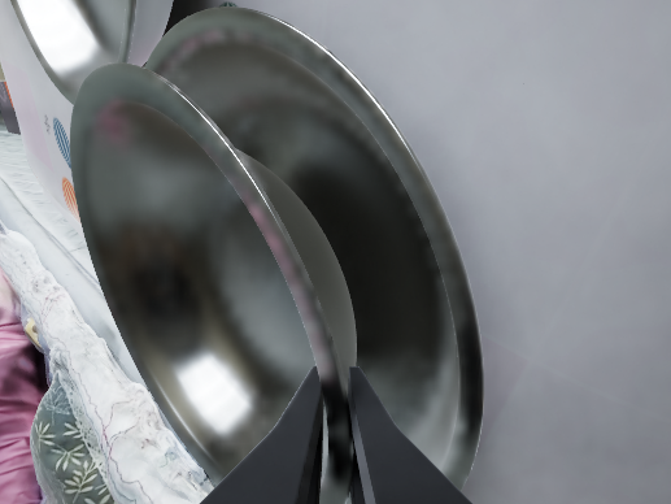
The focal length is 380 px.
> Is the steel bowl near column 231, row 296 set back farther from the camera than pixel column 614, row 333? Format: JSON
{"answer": true}
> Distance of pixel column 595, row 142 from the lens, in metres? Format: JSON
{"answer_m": 0.083}
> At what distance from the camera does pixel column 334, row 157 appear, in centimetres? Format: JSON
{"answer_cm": 13.6}
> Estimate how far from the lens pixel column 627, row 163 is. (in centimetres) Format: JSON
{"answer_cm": 8.0}
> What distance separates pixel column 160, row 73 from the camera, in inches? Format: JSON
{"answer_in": 5.6}
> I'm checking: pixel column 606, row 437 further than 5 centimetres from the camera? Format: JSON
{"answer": true}
